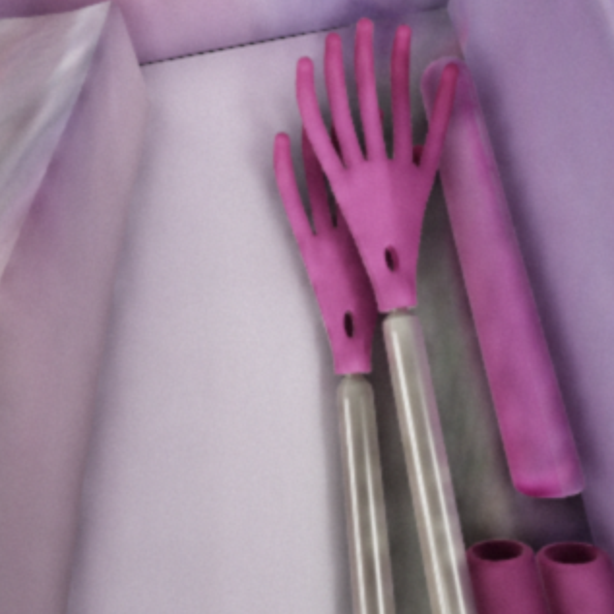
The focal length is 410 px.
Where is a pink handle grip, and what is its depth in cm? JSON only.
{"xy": [508, 353], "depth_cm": 8.4}
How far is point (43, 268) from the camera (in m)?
0.072
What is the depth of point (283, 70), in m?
0.123
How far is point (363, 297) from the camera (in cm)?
9.7
